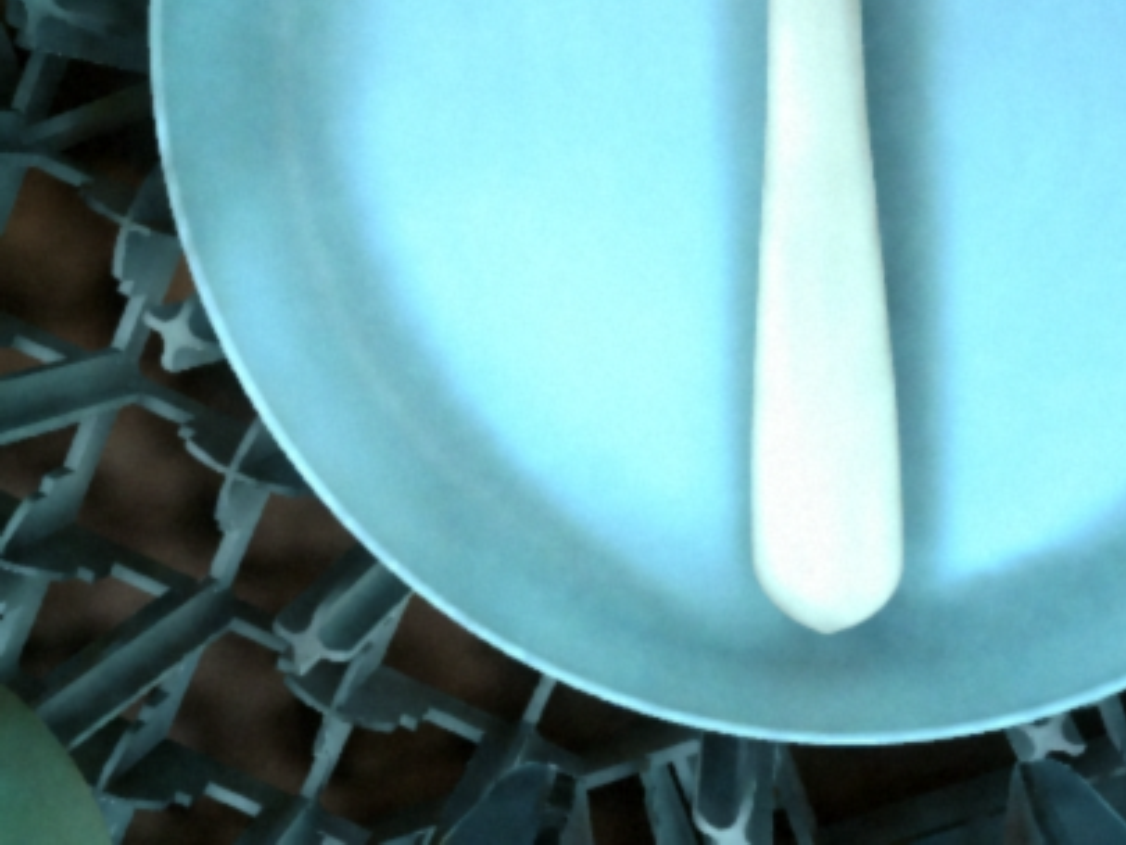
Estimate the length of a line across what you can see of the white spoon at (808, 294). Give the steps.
Real size ≈ 1.8 cm
Edge pixels: (759, 294), (886, 294)
Size in pixels = 886 - 759 = 127 px
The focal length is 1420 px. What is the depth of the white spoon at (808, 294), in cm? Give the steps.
Distance from the camera = focal length · real size / size in pixels = 1420 · 1.8 / 127 = 20.1 cm
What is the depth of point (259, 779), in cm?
33.0
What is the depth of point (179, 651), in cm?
28.0
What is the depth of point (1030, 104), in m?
0.204
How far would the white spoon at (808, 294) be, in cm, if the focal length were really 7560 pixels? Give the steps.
Distance from the camera = focal length · real size / size in pixels = 7560 · 1.8 / 127 = 107.1 cm
